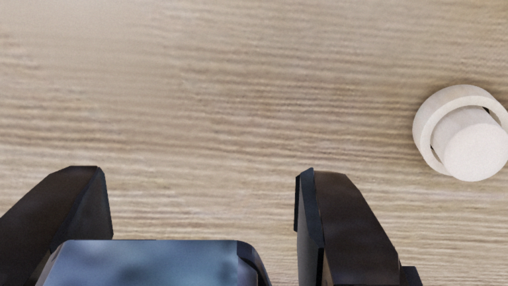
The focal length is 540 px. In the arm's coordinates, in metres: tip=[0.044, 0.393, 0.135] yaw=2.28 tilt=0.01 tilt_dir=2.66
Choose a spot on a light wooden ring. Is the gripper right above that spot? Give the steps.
Light wooden ring: pixel (432, 106)
Going straight down, the gripper lands at: (221, 63)
Offset right in the image ≈ 0.096 m
Offset up in the image ≈ -0.018 m
Image right, in the arm's axes = (cos(yaw), sin(yaw)) = (cos(2.28), sin(2.28)) = (-0.651, 0.759)
Image up, in the arm's axes = (-sin(yaw), cos(yaw)) = (-0.759, -0.651)
Move = offset right · image right + offset up · image up = 0.096 · (-0.651, 0.759) + (-0.018) · (-0.759, -0.651) = (-0.049, 0.085) m
New position = tip + move = (0.044, 0.393) + (-0.049, 0.085) = (-0.005, 0.478) m
Distance to move = √((-0.049)² + 0.085²) = 0.098 m
Lined up (within 0.02 m)? 0.098 ≥ 0.02, so no
